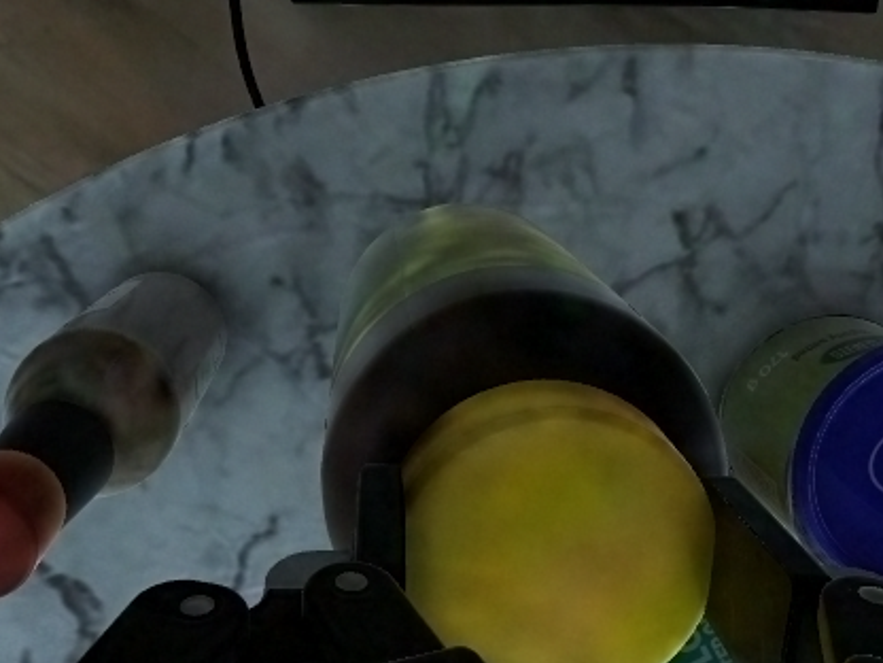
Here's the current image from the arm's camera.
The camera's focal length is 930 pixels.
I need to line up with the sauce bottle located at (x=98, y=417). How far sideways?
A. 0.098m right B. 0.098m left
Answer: B.
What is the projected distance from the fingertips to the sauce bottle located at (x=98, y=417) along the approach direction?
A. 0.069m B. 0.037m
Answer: A.
